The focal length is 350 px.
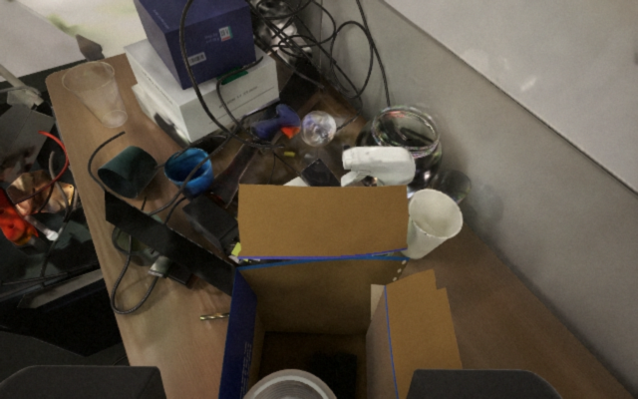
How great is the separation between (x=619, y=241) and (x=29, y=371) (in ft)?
2.009

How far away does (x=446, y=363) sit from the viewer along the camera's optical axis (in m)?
0.253

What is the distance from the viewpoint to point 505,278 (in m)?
0.603

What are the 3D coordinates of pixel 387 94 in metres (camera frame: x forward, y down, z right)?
(0.731, -0.222, 0.144)

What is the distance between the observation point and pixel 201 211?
58.8 cm

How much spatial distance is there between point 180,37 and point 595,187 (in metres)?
0.612

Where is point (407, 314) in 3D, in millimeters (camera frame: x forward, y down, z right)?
(306, 101, 78)

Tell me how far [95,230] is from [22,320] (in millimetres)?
396

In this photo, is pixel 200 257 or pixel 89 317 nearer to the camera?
pixel 200 257

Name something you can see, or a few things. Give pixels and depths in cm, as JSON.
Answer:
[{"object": "dark green cup", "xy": [120, 178], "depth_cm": 67.9}, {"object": "white carton", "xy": [192, 116], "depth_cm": 63.3}, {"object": "clear sphere", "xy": [322, 135], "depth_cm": 63.5}, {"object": "long black slab", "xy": [200, 255], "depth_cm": 54.5}, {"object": "clear cup", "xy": [96, 98], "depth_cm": 68.8}]

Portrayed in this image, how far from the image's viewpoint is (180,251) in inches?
21.24

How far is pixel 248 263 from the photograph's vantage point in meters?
0.571

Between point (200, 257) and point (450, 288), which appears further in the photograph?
point (450, 288)

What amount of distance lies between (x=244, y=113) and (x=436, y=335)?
0.575 m

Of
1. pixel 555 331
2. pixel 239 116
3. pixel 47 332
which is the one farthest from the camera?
pixel 47 332

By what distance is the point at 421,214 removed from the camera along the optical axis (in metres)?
0.615

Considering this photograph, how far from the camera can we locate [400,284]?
1.063 ft

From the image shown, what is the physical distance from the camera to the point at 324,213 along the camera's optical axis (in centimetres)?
34.9
